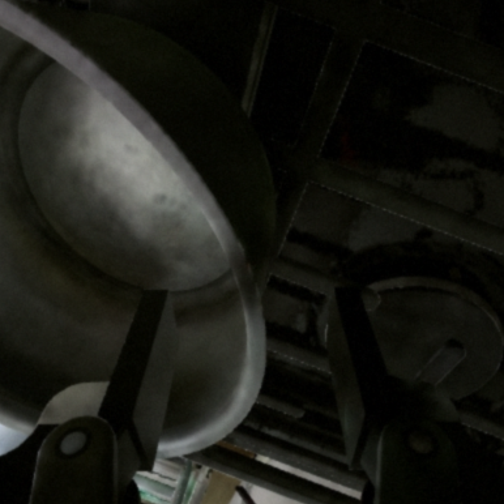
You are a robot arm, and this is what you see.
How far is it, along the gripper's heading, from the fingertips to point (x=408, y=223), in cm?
11.2
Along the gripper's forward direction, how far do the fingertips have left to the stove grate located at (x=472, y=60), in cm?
5.4
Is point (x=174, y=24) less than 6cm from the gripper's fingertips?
No
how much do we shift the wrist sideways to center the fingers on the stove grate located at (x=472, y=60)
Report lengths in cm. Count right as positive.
6.8
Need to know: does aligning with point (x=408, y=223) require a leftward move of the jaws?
No
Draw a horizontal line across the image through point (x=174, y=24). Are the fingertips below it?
Yes
